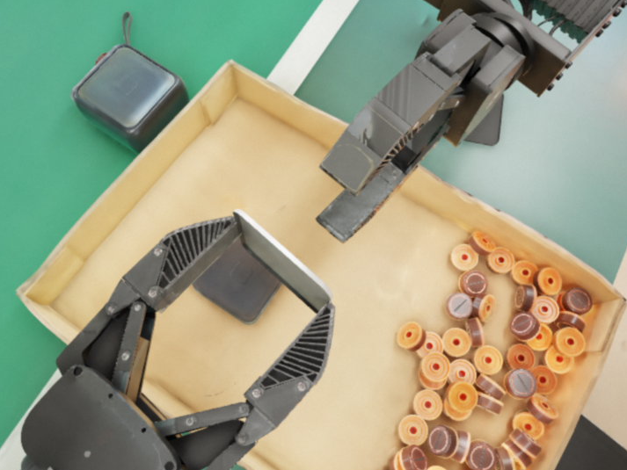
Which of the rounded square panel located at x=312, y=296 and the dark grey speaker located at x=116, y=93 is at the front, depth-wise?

rounded square panel

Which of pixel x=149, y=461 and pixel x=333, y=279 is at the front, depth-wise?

pixel x=149, y=461

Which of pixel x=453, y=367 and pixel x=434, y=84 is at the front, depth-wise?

pixel x=434, y=84

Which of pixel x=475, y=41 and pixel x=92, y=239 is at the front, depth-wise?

pixel x=475, y=41

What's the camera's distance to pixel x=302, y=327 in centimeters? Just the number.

51.7

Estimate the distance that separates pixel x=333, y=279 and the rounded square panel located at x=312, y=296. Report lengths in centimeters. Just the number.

20.1

